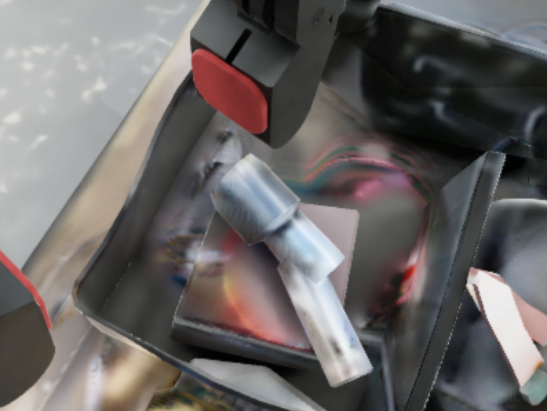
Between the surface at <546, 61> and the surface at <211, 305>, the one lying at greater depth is the surface at <546, 61>.
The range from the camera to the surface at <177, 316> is 305 mm.
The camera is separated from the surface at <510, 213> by 385 mm.
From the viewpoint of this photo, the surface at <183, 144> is 372 mm away.
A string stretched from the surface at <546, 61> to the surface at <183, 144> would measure 207 mm.
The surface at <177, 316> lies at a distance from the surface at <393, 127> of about 186 mm.
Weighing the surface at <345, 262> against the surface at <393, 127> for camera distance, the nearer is the surface at <345, 262>.
